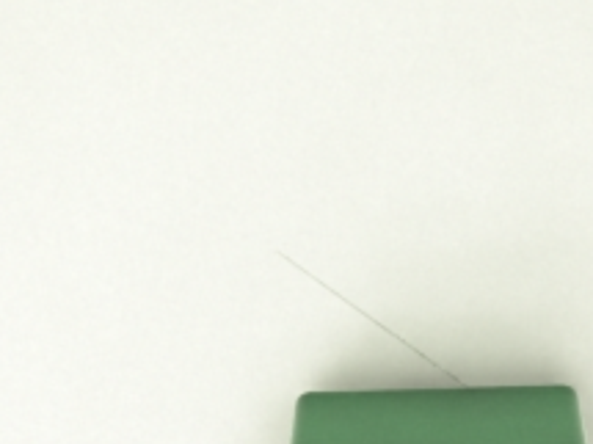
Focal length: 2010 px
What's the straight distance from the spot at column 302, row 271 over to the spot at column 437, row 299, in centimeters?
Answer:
2.4 centimeters
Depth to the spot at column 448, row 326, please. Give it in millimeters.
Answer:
346 millimeters
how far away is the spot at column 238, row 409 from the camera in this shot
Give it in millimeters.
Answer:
353 millimeters
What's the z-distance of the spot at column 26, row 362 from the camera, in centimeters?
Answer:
35.3 centimeters
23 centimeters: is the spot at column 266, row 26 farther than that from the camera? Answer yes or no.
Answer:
Yes
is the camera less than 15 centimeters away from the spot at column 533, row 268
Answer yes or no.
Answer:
No
